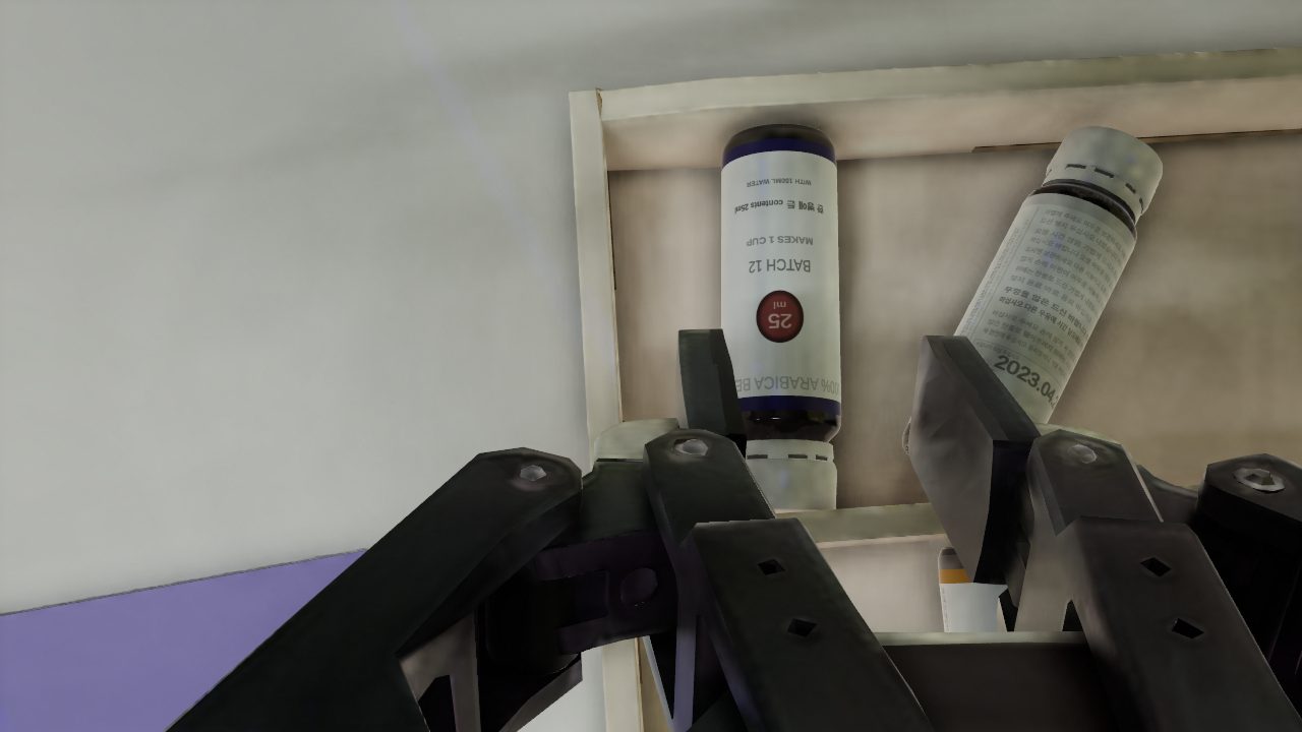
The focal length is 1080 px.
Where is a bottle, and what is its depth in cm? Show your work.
Position in the image: (802, 308)
Opposite edges: (776, 124), (782, 439)
Size in pixels = sqrt((782 - 776)^2 + (439 - 124)^2) = 315 px
Real size ≈ 6.4 cm
Depth = focal length * real size / size in pixels = 1080 * 6.4 / 315 = 21.9 cm
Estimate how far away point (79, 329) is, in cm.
23.2
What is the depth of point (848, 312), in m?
0.236
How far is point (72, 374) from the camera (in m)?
0.230
